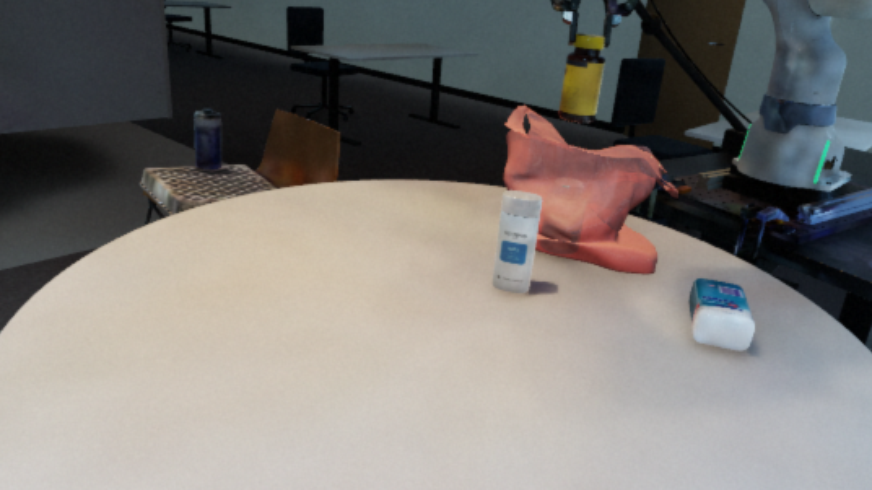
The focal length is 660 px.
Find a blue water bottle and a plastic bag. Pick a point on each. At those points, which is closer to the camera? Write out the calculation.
Blue water bottle: at (213, 150), depth ≈ 197.7 cm
Plastic bag: at (602, 238), depth ≈ 86.3 cm
Depths: 86.3 < 197.7
Closer to the camera: plastic bag
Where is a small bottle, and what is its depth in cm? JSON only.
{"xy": [514, 230], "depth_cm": 74.9}
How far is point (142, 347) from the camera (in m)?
0.611
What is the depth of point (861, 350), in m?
0.730
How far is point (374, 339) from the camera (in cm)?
66.0
